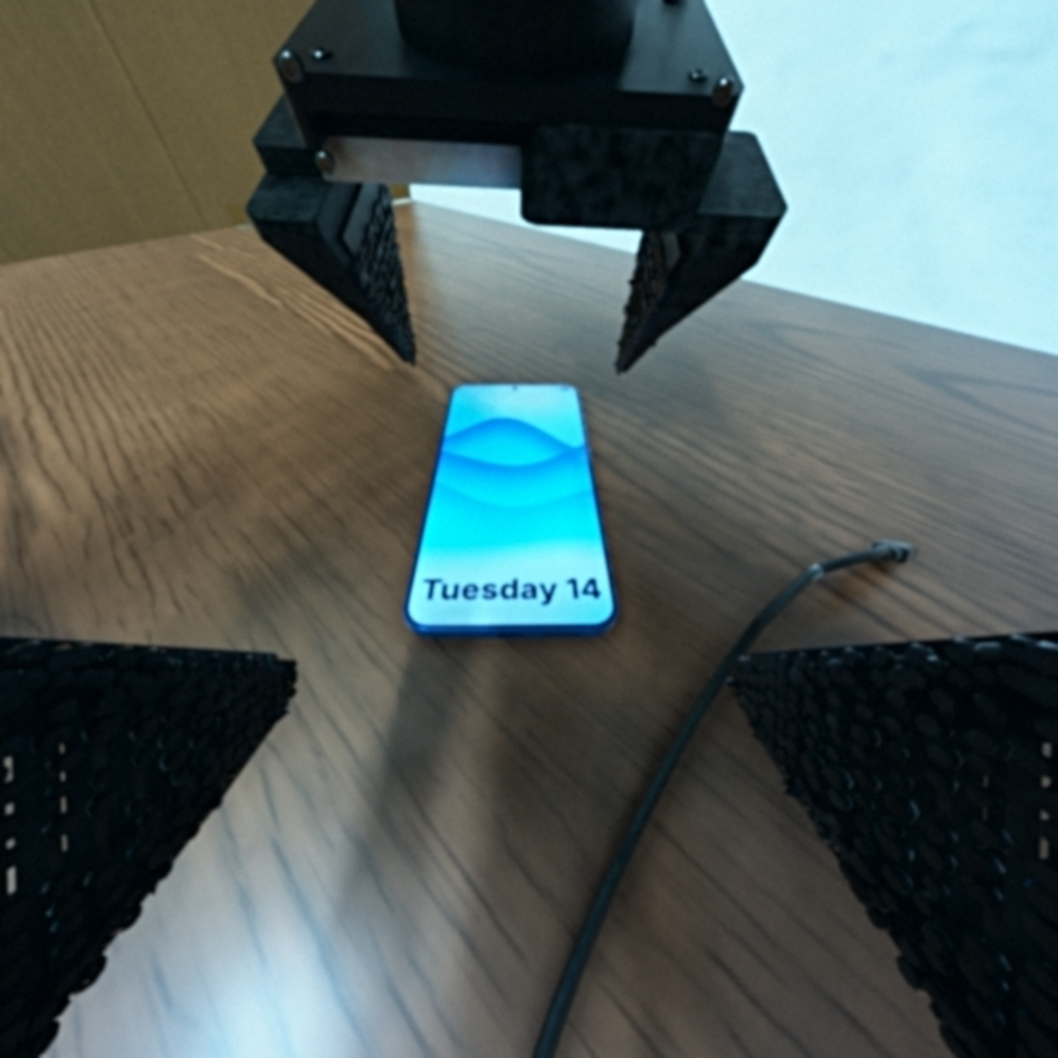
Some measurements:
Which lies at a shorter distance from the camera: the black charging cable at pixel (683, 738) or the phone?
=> black charging cable
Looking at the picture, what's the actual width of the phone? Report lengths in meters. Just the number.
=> 0.075
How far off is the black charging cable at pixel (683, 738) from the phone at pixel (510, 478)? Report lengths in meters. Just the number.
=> 0.119
